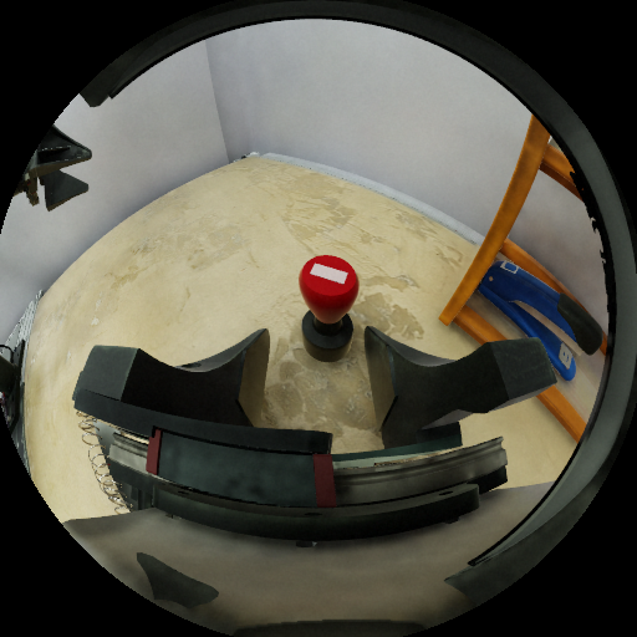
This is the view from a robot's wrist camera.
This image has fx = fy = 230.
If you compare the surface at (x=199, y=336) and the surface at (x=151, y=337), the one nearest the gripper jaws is the surface at (x=199, y=336).
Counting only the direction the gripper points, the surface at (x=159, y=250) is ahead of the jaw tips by 157 millimetres.
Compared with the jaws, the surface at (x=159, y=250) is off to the left.
